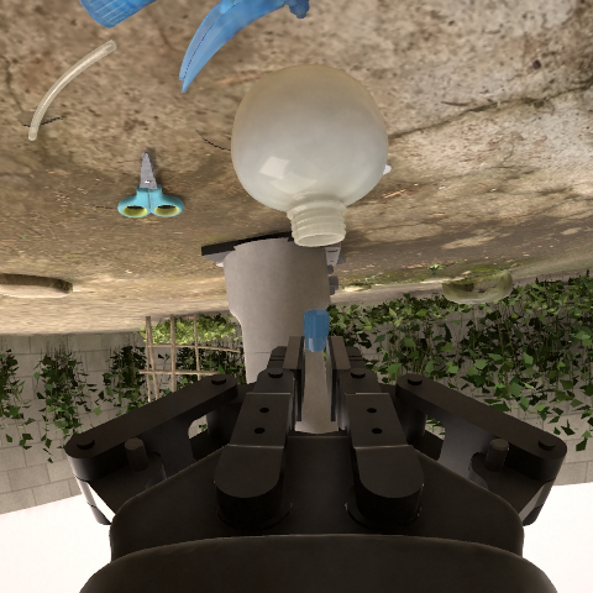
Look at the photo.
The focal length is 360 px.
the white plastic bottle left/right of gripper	left
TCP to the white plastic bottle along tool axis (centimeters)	1.0
